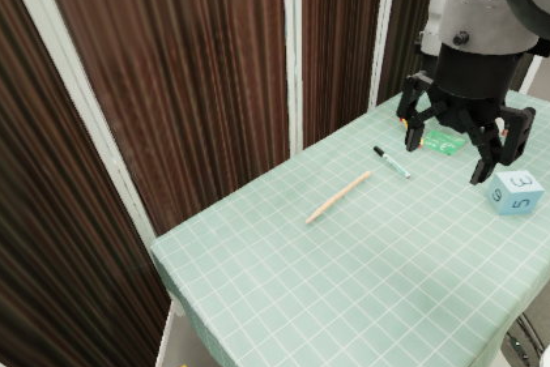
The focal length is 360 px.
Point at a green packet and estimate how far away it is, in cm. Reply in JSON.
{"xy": [438, 144], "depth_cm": 97.4}
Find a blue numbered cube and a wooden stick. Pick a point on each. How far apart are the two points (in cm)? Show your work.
Blue numbered cube: at (511, 199), depth ≈ 74.9 cm
Wooden stick: at (324, 205), depth ≈ 83.1 cm
Gap in the image plane ≈ 38.0 cm
Depth gap = 83.1 - 74.9 = 8.2 cm
Straight-line distance = √(gap in the image plane² + depth gap²) = √(38.0² + 8.2²) = 38.9 cm
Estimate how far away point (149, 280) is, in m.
1.204
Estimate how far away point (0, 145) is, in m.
0.609
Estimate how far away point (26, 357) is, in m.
0.655
